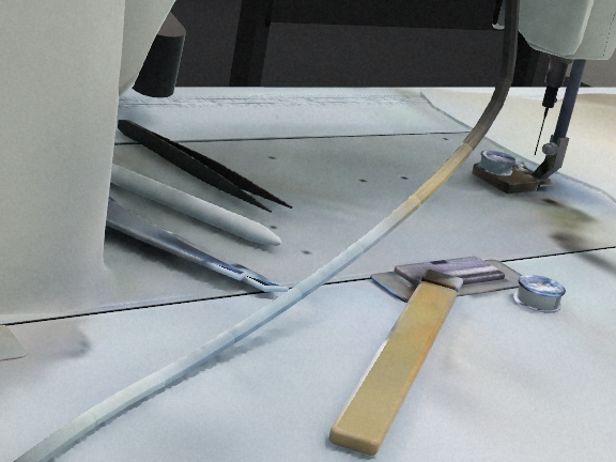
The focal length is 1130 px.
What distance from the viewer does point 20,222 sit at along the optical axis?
0.400 metres

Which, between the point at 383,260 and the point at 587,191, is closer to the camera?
the point at 383,260

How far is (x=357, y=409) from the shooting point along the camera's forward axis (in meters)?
0.379

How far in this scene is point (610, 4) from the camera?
0.619 meters

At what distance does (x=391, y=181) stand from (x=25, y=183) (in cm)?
27.8

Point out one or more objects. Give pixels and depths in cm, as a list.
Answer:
- white marking pen (198, 211): 52.1 cm
- metal bobbin (529, 292): 49.7 cm
- tan cleaning brush (379, 390): 39.3 cm
- brown seam guide (513, 186): 64.2 cm
- dark tweezers (206, 168): 57.0 cm
- large scissors (128, 221): 48.9 cm

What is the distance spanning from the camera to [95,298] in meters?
0.430

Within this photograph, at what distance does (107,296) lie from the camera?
1.431ft

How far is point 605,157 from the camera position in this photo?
2.367 feet

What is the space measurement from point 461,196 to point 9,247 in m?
0.298

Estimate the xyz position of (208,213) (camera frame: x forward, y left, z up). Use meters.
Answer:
(0.519, 0.046, 0.008)

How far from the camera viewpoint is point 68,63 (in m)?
0.386

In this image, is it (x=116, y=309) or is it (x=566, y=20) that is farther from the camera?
(x=566, y=20)

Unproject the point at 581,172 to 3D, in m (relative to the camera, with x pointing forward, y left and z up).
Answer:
(0.700, -0.170, 0.036)

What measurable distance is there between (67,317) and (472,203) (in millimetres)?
274

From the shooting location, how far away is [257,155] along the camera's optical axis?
63.1 cm

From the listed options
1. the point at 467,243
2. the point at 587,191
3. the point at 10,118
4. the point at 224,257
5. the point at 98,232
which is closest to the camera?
the point at 10,118

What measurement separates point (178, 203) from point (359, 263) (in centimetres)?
9.0
